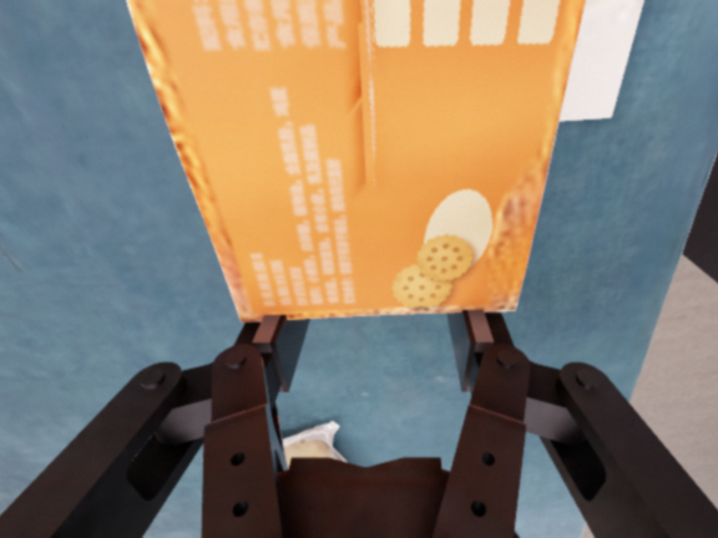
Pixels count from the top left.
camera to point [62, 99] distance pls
From the viewpoint of this photo, point [62, 99] is 17.4cm away.
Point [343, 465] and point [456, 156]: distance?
The straight-line distance between point [343, 465] and point [456, 156] is 7.1cm.
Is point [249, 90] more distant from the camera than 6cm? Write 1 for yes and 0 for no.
1
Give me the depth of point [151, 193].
The photo places point [151, 193] at a depth of 19.8cm.
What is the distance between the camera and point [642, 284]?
Along the camera's viewing axis, point [642, 284] is 20.5cm out.
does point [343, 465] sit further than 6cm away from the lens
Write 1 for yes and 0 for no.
1
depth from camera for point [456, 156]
Looking through the camera, point [456, 156] is about 8.2cm away.
